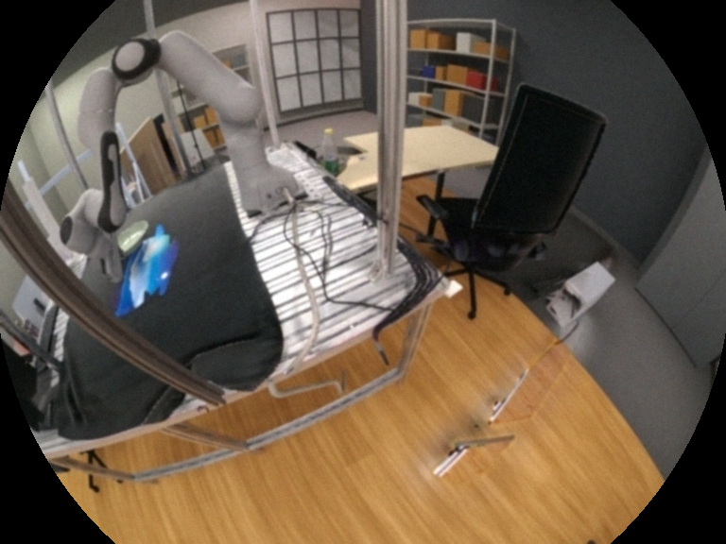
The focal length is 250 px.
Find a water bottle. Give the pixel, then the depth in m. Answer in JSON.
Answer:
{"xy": [331, 146], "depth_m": 0.993}

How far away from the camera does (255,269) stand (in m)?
0.588

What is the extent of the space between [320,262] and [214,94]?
20.05 inches

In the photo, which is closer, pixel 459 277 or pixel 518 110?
pixel 518 110

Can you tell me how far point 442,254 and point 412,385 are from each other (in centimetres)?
92.5

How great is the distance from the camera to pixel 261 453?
0.857 m

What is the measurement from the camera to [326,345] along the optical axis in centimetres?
45.5

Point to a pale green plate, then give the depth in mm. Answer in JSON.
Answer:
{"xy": [131, 234], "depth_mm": 681}

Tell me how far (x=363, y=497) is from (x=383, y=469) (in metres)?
0.151

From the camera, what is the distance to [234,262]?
0.610 meters

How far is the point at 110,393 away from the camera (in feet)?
1.097

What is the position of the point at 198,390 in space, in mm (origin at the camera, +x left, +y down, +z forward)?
(249, 180, 300)

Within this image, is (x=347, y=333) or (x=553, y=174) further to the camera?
(x=553, y=174)

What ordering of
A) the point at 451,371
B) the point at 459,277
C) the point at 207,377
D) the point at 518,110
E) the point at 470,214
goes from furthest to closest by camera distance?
1. the point at 459,277
2. the point at 470,214
3. the point at 451,371
4. the point at 518,110
5. the point at 207,377

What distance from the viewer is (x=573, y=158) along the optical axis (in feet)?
1.883

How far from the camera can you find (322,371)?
1.154 metres

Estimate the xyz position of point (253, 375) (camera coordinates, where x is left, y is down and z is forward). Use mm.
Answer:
(193, 183, 395)

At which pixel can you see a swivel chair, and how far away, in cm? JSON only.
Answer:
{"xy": [494, 221], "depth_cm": 85.2}

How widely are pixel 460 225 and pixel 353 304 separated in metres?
0.844

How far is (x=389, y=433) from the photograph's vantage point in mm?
942
